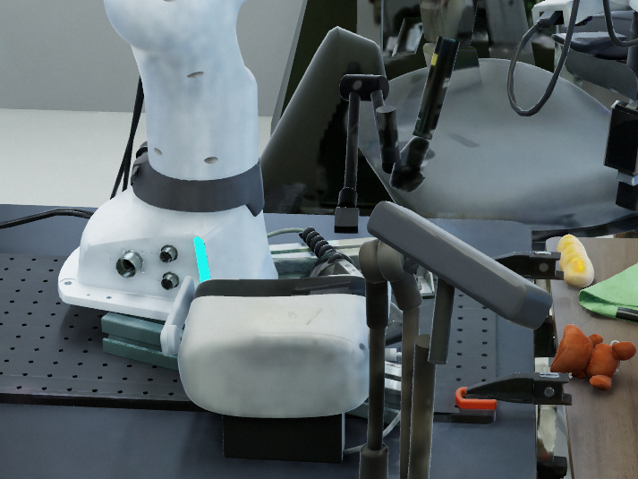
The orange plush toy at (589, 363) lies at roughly 178cm from the camera.
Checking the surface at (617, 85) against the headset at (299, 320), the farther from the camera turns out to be the surface at (617, 85).
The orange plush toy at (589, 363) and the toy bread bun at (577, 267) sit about 21cm from each other.
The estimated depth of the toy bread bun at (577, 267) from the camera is 197cm.
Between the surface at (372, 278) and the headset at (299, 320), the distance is 13cm.
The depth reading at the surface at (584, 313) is 191cm.
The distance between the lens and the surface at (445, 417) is 170cm.
